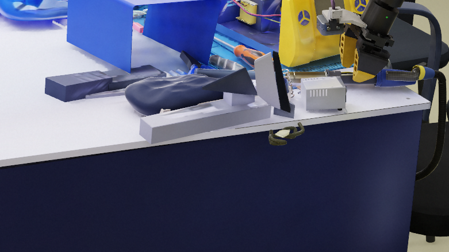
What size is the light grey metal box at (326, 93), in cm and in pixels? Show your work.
True size ≈ 8.5 cm
Opposite edges: (300, 93), (346, 93)
Size in pixels = 346 − 300 = 46 px
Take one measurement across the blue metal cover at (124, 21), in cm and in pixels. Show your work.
True size ≈ 27.8 cm
Opposite edges: (67, 21), (217, 21)
Size in pixels = 217 − 67 = 150 px
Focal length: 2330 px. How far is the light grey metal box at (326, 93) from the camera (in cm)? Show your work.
Distance from the camera = focal length × true size ÷ size in pixels = 2330 × 8.5 ÷ 46 = 430.5 cm
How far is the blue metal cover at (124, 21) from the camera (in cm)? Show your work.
Distance from the camera = focal length × true size ÷ size in pixels = 2330 × 27.8 ÷ 150 = 431.8 cm
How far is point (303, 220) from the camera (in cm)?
410.3
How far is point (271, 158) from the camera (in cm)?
401.9
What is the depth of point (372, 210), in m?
4.18
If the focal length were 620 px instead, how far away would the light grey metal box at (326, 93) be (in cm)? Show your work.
Distance from the camera = focal length × true size ÷ size in pixels = 620 × 8.5 ÷ 46 = 114.6 cm
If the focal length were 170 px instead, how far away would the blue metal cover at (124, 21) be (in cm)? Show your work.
Distance from the camera = focal length × true size ÷ size in pixels = 170 × 27.8 ÷ 150 = 31.5 cm
